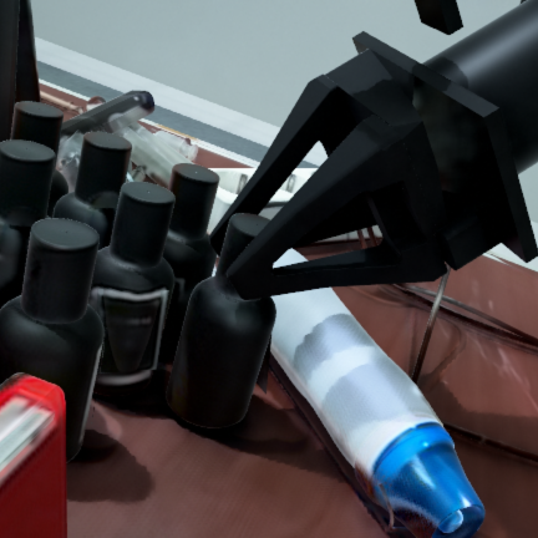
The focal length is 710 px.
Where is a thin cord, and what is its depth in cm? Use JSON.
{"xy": [528, 456], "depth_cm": 34.1}
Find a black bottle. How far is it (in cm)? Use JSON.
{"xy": [214, 324], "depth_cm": 27.0}
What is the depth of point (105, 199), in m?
0.31
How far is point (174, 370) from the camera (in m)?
0.29
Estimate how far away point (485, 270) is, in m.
0.56
